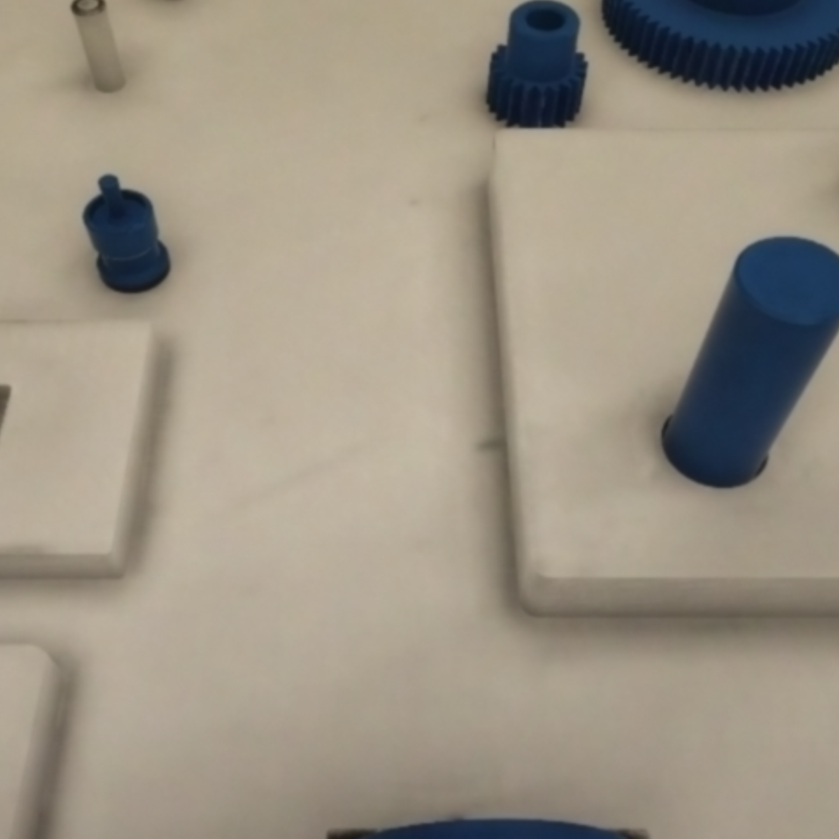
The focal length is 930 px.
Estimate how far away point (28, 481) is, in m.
0.15
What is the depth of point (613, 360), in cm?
16.1
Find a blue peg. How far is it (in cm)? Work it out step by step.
Position in the image: (752, 351)
Edge pixels: (682, 475), (817, 243)
Size in the image = sqrt((817 - 682)^2 + (475 - 243)^2) = 268 px
Actual size: about 3.9 cm
Depth = focal length * actual size / size in the image = 930 * 3.9 / 268 = 13.5 cm
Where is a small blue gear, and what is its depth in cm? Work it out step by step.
Position in the image: (546, 99)
Edge pixels: (490, 64), (588, 64)
Size in the image = 588 - 490 = 98 px
Actual size: about 2.2 cm
Depth = focal length * actual size / size in the image = 930 * 2.2 / 98 = 20.9 cm
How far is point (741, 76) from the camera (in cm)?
21.8
